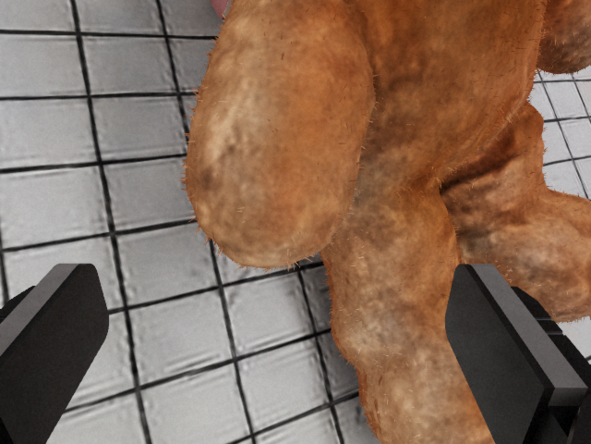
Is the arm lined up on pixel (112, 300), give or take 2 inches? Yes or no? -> no
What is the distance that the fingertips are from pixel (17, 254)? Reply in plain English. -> About 5.9 inches.
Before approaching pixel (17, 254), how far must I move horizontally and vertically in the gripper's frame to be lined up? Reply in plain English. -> The alignment correction needed for pixel (17, 254) in the gripper's frame is 4.9 inches left and 1.5 inches down.
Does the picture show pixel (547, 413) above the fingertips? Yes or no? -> No.
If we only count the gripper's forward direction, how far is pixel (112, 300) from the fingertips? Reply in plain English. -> Pixel (112, 300) is 2.9 inches ahead.
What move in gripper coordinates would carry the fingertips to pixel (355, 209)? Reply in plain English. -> Shift 1.3 inches right, 0.8 inches down and 3.2 inches forward.
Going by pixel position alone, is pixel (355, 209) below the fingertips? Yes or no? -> No.
